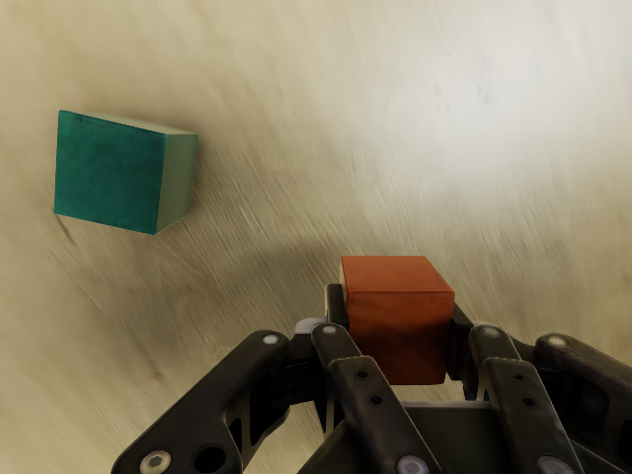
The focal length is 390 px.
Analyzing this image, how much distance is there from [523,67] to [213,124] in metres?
0.179

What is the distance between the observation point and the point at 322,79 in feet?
0.717

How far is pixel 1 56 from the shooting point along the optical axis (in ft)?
0.723

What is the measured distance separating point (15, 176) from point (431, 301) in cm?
25.3

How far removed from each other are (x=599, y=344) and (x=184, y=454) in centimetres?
28.6

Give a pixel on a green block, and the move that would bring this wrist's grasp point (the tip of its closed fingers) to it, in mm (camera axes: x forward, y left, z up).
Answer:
(156,174), offset (15, 105, 60)

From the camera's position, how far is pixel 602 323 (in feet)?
0.832

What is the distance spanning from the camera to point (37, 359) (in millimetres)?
272

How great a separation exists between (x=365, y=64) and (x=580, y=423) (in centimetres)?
19.0

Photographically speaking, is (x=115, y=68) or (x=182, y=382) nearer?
(x=115, y=68)

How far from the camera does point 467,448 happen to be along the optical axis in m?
0.080

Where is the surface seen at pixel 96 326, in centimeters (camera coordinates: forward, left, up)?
(26.4, 14.8, -6.0)

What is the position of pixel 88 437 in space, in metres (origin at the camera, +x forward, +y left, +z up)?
(0.288, 0.168, -0.148)

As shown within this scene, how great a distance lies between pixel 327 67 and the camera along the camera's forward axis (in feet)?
0.711

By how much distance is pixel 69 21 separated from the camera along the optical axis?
214 millimetres

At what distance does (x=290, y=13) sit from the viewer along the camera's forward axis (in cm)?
21.0

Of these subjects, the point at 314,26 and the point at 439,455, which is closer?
the point at 439,455

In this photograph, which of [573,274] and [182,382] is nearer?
[573,274]
